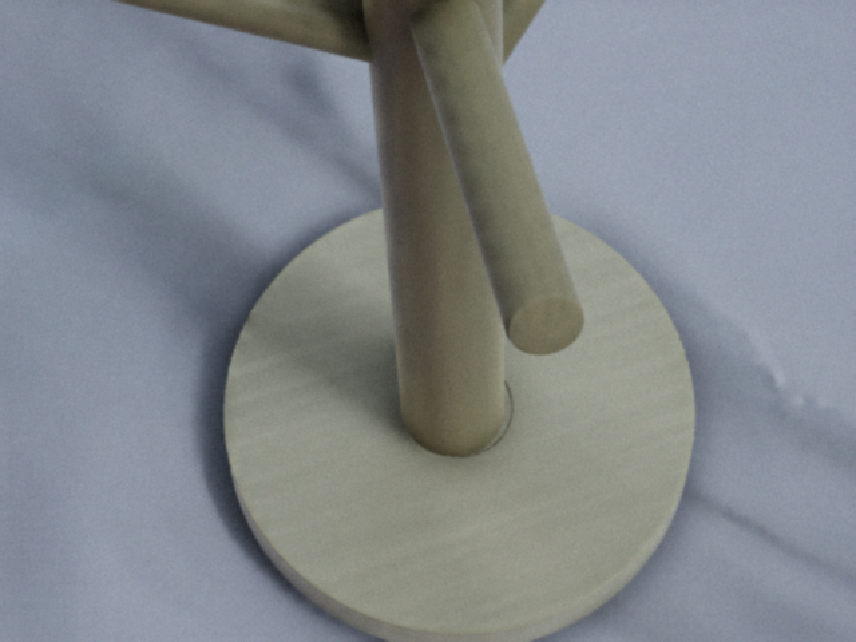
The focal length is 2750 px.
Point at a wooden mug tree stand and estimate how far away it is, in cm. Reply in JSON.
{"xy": [474, 369], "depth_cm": 48.6}
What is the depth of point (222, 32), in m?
0.573
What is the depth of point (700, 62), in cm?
56.9
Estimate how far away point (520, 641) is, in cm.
51.7
